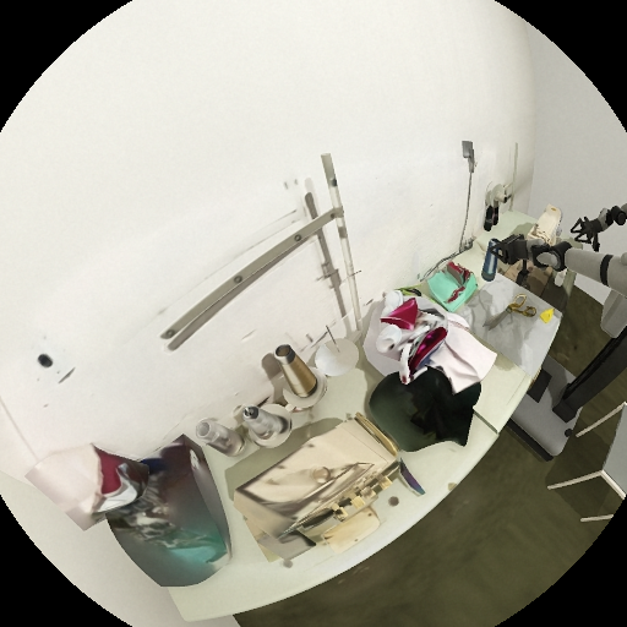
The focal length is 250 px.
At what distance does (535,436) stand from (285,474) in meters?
1.225

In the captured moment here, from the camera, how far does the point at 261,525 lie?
395mm

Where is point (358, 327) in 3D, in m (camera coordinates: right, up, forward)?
(0.130, -0.041, 0.717)

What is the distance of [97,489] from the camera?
1.199ft

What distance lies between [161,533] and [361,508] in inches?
20.80

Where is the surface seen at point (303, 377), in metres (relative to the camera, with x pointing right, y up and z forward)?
(-0.024, -0.149, 0.565)

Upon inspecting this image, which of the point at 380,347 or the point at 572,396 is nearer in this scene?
the point at 380,347

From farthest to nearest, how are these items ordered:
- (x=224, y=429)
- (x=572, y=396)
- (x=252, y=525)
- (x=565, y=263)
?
(x=572, y=396) > (x=224, y=429) > (x=252, y=525) > (x=565, y=263)

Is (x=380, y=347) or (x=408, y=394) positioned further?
(x=380, y=347)

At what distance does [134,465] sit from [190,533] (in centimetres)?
24.9

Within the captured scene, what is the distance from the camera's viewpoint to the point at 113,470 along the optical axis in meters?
0.422

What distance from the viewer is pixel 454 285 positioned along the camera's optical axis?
79.5cm

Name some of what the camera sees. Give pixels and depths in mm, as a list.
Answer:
- pale pink cloth (474, 360): 556 mm
- mint green box (442, 285): 804 mm
- blue thread spool (492, 262): 637 mm
- thread stand (344, 353): 684 mm

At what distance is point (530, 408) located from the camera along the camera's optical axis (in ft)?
2.753

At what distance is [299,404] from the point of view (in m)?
0.612

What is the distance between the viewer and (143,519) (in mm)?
392

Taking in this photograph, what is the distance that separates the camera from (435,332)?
0.564 meters

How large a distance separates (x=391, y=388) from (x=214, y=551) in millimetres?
635
